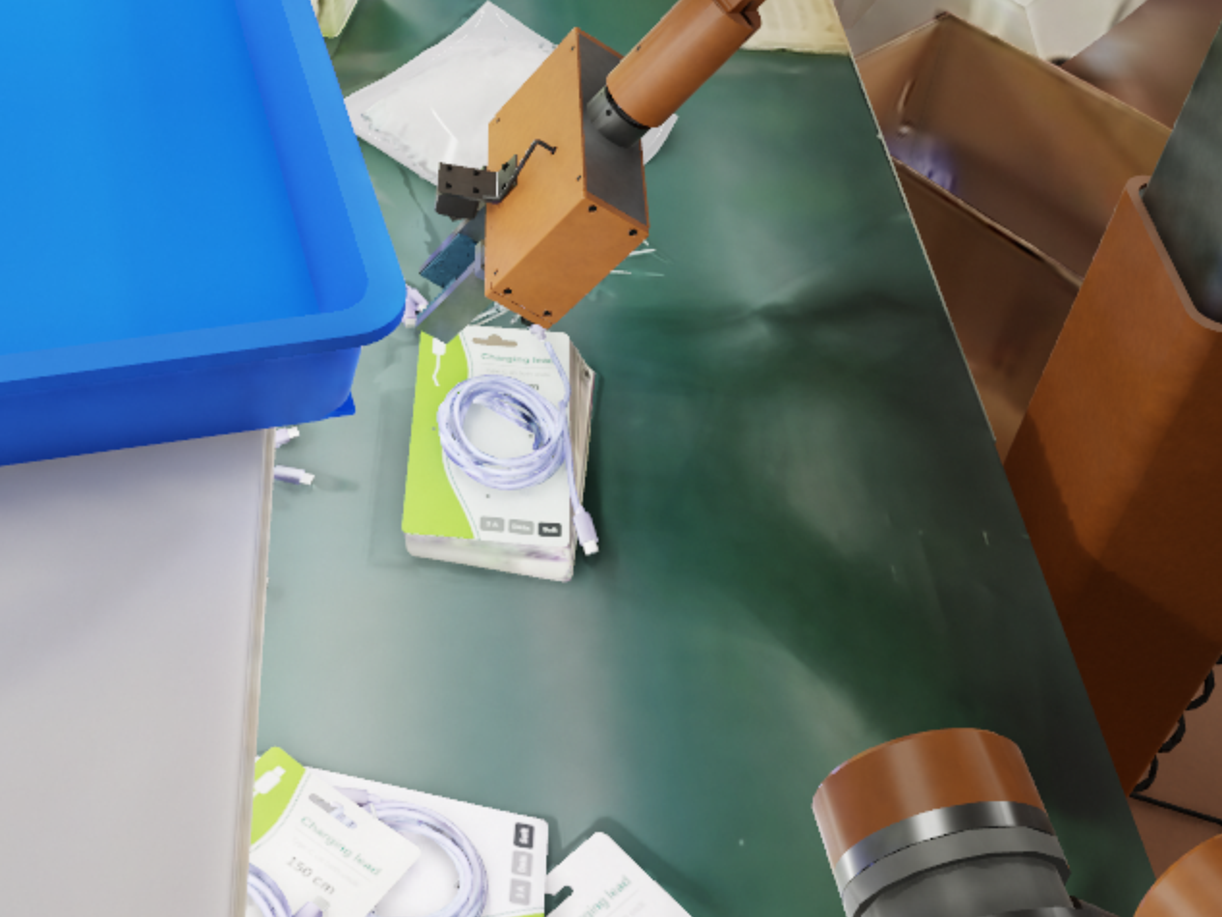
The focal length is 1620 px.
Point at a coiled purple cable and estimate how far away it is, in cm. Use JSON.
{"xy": [531, 402], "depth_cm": 102.5}
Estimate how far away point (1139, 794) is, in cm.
140.3
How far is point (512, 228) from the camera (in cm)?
88.5
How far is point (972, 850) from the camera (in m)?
0.320
